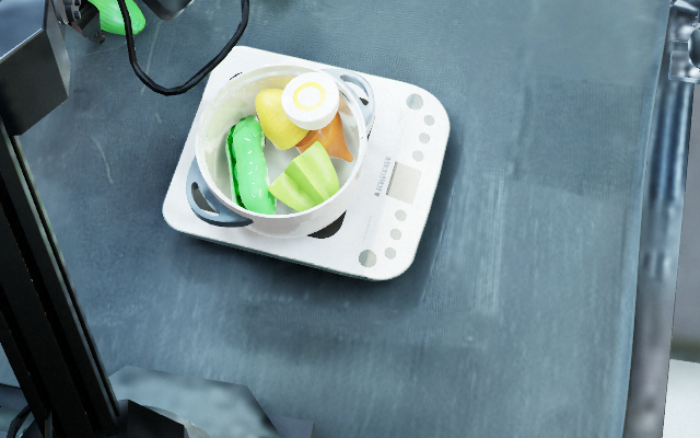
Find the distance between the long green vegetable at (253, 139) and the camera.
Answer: ~983 millimeters
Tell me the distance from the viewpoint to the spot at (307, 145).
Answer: ~981 millimeters
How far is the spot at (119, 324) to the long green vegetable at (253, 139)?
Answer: ~164 millimeters
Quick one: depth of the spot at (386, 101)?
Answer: ~1023 millimeters
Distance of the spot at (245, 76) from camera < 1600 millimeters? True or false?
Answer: true
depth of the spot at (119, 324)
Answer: ~1007 millimeters
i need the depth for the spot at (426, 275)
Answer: ~1007 millimeters
